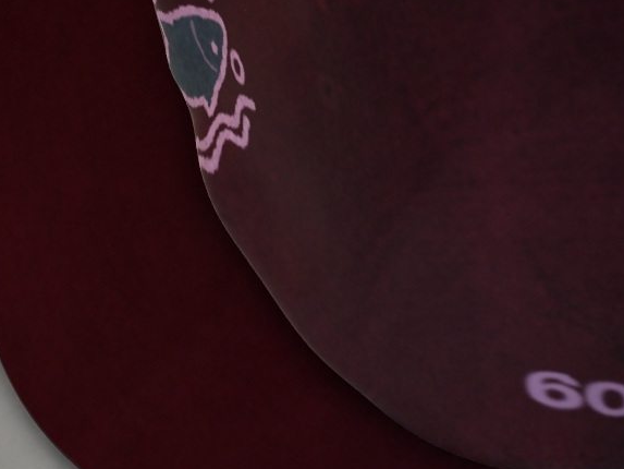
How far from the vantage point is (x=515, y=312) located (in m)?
0.573

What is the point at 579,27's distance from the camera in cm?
51.4

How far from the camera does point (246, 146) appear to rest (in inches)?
23.65

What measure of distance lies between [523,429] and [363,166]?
2.99 inches

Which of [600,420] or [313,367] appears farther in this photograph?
[313,367]

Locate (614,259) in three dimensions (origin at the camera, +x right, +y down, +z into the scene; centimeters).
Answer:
(5.1, 0.4, 54.8)

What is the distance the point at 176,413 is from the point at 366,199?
0.360 feet

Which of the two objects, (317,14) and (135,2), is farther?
(135,2)

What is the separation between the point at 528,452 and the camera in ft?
2.015

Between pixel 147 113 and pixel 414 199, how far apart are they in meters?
0.115

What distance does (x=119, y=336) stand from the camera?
0.665 metres

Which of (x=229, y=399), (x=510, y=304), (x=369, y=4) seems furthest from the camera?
(x=229, y=399)

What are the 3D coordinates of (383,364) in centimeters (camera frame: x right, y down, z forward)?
(1.4, 2.5, 61.0)

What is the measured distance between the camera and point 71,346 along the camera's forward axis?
2.214 feet

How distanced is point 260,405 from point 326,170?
0.291 ft

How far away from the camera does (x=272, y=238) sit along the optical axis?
0.613 metres

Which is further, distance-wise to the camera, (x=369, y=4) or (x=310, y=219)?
(x=310, y=219)

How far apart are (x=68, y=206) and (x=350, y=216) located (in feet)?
0.377

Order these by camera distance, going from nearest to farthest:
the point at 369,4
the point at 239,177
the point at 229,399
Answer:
the point at 369,4 < the point at 239,177 < the point at 229,399

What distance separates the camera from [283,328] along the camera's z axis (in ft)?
2.102

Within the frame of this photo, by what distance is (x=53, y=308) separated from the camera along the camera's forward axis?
2.224 feet

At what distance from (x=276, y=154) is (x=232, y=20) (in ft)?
0.085

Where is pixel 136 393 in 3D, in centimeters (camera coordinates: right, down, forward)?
(-3.6, 3.3, 66.4)
